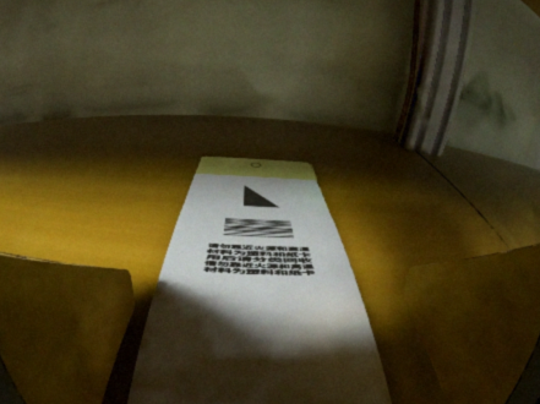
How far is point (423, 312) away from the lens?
70 millimetres

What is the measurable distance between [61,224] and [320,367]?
0.136 m

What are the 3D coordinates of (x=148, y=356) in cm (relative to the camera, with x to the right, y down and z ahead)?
(-3.4, 4.6, 6.1)

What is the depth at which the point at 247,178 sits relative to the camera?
0.154m

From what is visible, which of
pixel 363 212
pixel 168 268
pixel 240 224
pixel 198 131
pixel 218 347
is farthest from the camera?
pixel 198 131

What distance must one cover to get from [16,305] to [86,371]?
0.029 metres

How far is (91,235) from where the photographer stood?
4.16 inches

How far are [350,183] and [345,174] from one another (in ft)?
0.039

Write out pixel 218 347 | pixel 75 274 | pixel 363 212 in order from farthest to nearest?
pixel 363 212, pixel 218 347, pixel 75 274

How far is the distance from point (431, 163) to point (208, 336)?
0.250 m

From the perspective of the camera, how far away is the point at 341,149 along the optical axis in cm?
22.2

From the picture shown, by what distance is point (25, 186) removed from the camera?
0.127 metres

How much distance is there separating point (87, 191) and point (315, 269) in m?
0.137

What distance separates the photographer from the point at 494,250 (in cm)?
12.6

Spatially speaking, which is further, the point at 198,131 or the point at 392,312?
the point at 198,131

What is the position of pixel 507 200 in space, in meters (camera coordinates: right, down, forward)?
(0.237, 0.001, 0.186)

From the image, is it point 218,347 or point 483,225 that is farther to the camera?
point 483,225

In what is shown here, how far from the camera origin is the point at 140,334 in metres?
0.073

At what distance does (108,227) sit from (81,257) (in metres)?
0.023

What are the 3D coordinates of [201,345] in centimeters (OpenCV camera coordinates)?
(-2.0, 4.3, 6.8)

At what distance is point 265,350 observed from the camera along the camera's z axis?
6.9 centimetres

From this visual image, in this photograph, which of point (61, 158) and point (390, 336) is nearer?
point (390, 336)

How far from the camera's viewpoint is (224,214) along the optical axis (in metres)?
0.122
